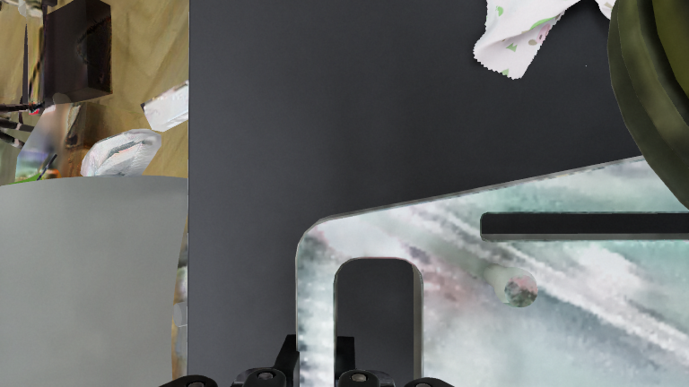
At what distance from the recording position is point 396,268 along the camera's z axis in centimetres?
30.3

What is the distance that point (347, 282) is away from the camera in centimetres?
32.3

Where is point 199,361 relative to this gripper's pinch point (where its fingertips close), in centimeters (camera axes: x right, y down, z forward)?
(-12.4, 8.9, 22.8)

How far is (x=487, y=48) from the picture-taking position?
26.8 cm

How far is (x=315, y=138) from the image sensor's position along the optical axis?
343 millimetres

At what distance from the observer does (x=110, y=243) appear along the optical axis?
0.644m

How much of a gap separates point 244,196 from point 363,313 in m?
0.146

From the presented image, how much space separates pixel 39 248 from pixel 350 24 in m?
0.535

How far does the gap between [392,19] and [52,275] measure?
0.579 metres

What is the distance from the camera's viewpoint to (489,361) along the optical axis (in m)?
0.151

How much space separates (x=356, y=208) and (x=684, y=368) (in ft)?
0.686

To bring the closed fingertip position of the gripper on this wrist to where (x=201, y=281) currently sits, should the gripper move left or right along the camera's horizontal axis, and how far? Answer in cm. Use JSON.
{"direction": "left", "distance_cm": 12.3}

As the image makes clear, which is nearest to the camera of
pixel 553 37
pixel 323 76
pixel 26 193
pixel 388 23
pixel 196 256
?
pixel 553 37

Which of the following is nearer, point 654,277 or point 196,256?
point 654,277

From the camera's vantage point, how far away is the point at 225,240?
0.389 metres

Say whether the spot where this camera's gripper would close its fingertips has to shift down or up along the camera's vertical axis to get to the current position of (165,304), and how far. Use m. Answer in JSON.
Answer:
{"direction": "down", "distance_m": 0.112}

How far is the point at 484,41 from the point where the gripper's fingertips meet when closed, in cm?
20.8

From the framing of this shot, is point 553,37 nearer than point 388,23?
Yes

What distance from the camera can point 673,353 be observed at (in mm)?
149

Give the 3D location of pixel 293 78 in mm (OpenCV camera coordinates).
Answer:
(-42, -95, 356)

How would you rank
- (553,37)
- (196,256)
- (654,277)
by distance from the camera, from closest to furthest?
(654,277), (553,37), (196,256)

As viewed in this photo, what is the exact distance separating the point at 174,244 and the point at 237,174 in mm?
382

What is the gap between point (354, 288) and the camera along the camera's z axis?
1.049 ft

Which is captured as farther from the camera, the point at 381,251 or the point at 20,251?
the point at 20,251

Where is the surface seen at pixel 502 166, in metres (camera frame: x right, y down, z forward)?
(0.098, -0.017, 0.270)

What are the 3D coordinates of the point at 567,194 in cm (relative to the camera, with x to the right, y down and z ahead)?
(7.7, 0.0, 15.0)

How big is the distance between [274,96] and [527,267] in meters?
0.270
